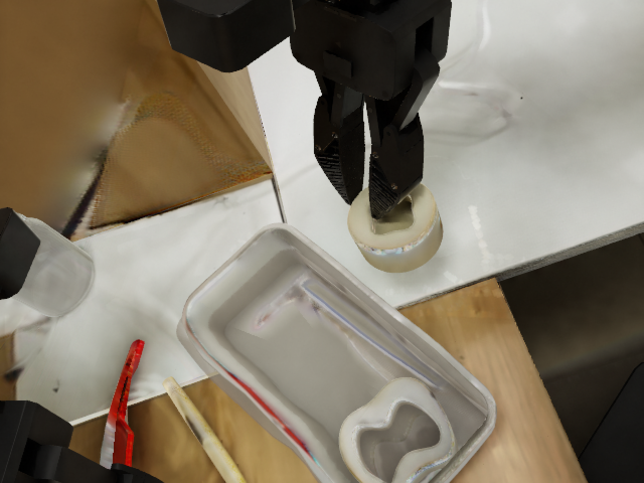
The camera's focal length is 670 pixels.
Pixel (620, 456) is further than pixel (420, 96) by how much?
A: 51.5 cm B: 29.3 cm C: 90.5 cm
A
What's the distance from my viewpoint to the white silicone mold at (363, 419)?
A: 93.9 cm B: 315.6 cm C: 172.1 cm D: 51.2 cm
D
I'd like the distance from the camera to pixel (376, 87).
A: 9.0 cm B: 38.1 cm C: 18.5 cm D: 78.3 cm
B
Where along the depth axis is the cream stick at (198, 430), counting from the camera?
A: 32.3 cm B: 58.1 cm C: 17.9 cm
B
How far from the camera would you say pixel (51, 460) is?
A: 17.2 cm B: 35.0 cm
B
